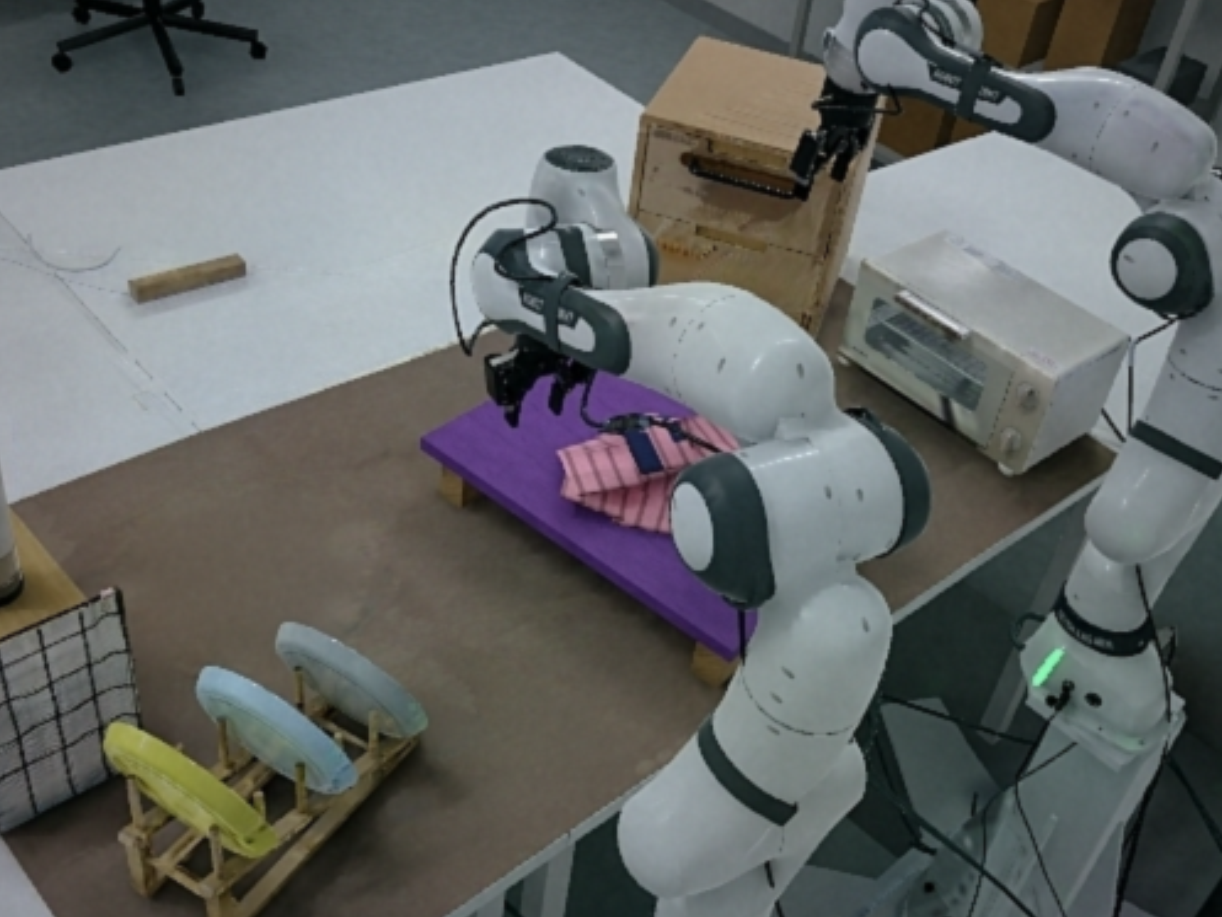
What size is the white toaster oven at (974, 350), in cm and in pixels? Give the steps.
True size: about 42.5 cm
Edge pixels: (855, 281), (1096, 421)
Size in the image = sqrt((1096 - 855)^2 + (421 - 281)^2) = 279 px
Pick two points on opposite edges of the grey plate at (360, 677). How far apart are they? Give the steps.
True size: about 17.7 cm
Edge pixels: (277, 634), (421, 730)
Size in the image = sqrt((421 - 277)^2 + (730 - 634)^2) = 173 px
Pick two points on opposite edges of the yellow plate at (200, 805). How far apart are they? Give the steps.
True size: about 17.4 cm
Edge pixels: (108, 731), (267, 851)
Size in the image = sqrt((267 - 108)^2 + (851 - 731)^2) = 199 px
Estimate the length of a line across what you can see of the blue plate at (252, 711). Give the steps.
True size: about 17.6 cm
Edge pixels: (198, 681), (352, 784)
Size in the image = sqrt((352 - 198)^2 + (784 - 681)^2) = 185 px
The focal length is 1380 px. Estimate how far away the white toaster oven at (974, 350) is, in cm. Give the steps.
Distance from the camera = focal length * true size / size in the image = 1380 * 42.5 / 279 = 210.2 cm
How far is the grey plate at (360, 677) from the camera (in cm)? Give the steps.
Distance from the camera = focal length * true size / size in the image = 1380 * 17.7 / 173 = 141.2 cm
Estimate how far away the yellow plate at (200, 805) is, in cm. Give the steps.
Distance from the camera = focal length * true size / size in the image = 1380 * 17.4 / 199 = 120.7 cm
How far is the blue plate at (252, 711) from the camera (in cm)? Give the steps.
Distance from the camera = focal length * true size / size in the image = 1380 * 17.6 / 185 = 131.3 cm
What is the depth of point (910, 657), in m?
2.81
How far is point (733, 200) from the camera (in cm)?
211.9
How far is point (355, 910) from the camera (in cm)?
136.3
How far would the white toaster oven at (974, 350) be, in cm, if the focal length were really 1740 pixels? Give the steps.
Distance from the camera = focal length * true size / size in the image = 1740 * 42.5 / 279 = 265.1 cm
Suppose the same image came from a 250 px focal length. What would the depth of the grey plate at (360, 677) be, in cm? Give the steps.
Distance from the camera = focal length * true size / size in the image = 250 * 17.7 / 173 = 25.6 cm
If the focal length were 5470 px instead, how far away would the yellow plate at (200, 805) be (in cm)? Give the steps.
Distance from the camera = focal length * true size / size in the image = 5470 * 17.4 / 199 = 478.3 cm
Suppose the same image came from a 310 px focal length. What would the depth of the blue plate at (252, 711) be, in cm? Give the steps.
Distance from the camera = focal length * true size / size in the image = 310 * 17.6 / 185 = 29.5 cm
